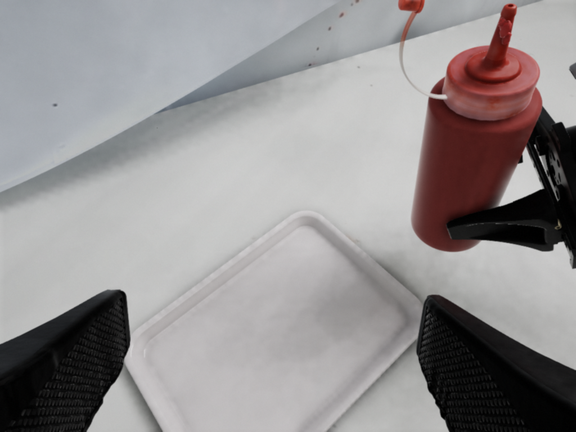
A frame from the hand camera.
Straight-line distance, the spot at pixel (252,88) to the red sauce bottle at pixel (475,168): 447 mm.
Straight-line distance, the spot at pixel (388,165) to the spot at pixel (414,223): 168 mm.
Straight-line distance, the spot at pixel (247,275) to the spot at pixel (486,68): 300 mm.
Straight-line distance, the spot at pixel (172,94) to the spot at pixel (100,304): 420 mm.
Of the spot at pixel (100,304) and the spot at pixel (486,68), the one farther from the camera is the spot at pixel (486,68).
From the lens, the red sauce bottle at pixel (475,168) is about 259 mm away.
The spot at pixel (252,88) sits 625 mm from the camera.
